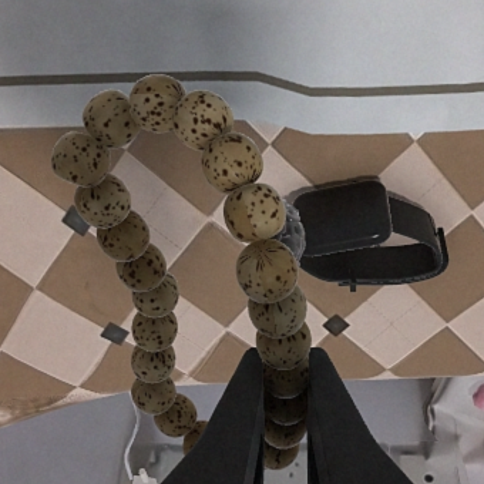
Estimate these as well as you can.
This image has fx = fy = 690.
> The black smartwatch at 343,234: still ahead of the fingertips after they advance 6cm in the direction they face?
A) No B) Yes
B) Yes
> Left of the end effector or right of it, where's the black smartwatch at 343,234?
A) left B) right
B) right
